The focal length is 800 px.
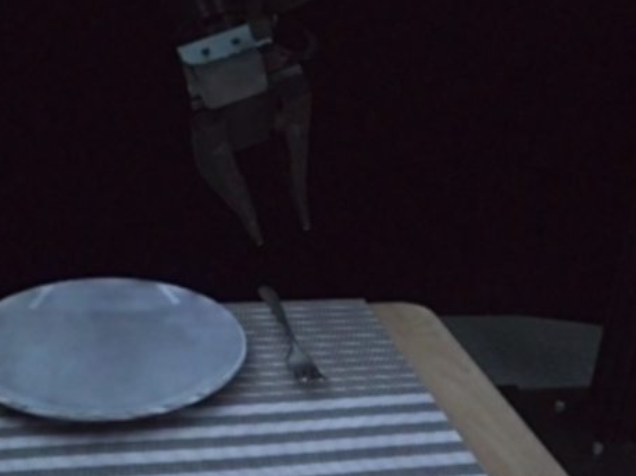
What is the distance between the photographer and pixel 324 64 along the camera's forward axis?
1398 millimetres

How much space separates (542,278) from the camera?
1.66 metres

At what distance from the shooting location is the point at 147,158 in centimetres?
141.4

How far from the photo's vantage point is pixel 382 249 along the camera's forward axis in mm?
1559

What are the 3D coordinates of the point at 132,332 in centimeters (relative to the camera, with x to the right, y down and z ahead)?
(-14.4, 7.3, 61.1)

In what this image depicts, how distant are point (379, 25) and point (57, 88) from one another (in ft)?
1.85

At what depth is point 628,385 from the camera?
153.7cm

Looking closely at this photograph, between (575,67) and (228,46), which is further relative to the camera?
(575,67)

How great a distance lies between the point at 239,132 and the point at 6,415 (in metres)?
0.27

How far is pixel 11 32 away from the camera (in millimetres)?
1318

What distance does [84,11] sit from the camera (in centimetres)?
131.1

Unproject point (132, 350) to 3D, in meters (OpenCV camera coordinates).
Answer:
(-0.138, 0.084, 0.586)

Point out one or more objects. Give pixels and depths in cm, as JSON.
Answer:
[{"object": "silver fork", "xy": [306, 362], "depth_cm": 59.8}, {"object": "white round plate", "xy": [163, 329], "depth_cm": 62.0}]

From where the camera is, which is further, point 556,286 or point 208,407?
point 556,286

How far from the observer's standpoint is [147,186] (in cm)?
143.5

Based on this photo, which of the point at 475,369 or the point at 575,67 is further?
the point at 575,67

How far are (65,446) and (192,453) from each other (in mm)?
78

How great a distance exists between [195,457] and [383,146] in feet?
3.46
